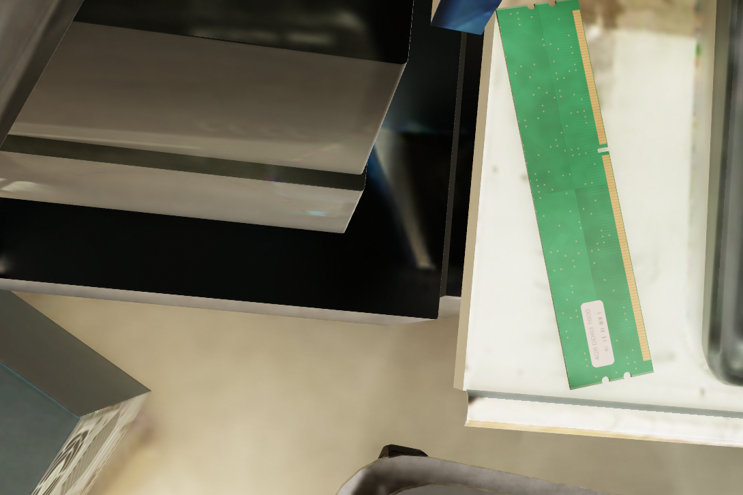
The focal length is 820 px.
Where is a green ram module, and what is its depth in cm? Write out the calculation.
Position in the image: (555, 168)
Edges: (536, 2), (612, 381)
Size in the image = √((612 - 536)² + (381 - 2)²) = 387 px
Actual size ≈ 13.3 cm
Depth = focal length · actual size / size in the image = 820 · 13.3 / 387 = 28.2 cm
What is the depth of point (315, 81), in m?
0.306
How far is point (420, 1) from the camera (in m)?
0.680
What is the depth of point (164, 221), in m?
0.628
